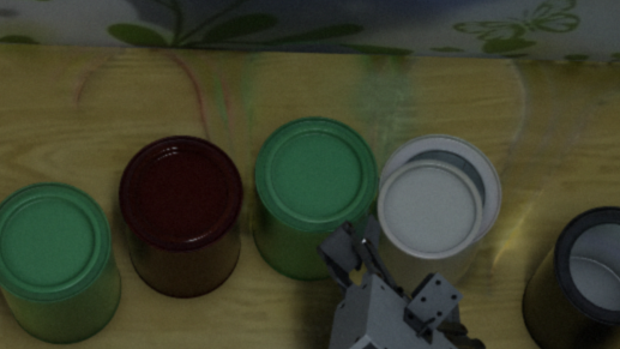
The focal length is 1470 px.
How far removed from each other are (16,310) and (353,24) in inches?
15.41

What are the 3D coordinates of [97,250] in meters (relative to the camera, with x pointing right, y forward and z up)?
(-0.172, 1.191, -0.061)

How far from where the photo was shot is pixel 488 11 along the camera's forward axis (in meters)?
1.26

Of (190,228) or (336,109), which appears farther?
(336,109)

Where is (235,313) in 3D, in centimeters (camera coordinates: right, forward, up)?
(-6.7, 132.5, -12.5)

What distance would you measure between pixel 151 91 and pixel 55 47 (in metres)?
0.10

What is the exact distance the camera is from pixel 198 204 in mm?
1213

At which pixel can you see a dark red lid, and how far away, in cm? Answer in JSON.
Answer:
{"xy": [176, 202], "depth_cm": 121.2}

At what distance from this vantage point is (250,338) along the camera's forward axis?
1.32 metres

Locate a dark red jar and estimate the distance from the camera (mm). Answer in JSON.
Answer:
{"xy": [222, 256], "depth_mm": 1256}

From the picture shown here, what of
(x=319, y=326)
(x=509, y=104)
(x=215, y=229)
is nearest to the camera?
(x=215, y=229)

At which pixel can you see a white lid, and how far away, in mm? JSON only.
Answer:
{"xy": [437, 208], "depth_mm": 1220}

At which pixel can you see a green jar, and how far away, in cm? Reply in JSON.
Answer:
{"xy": [100, 299], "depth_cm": 124.0}

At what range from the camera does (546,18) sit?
1307mm

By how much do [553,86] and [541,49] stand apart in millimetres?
44

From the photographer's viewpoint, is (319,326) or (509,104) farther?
(509,104)

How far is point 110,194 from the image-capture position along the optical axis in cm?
135.8

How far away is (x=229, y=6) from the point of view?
50.68 inches

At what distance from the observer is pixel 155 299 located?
132.6 cm

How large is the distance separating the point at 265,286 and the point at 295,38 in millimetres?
231

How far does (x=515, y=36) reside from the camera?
134.9 centimetres

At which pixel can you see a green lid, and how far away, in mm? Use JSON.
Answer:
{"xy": [58, 247], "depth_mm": 1193}
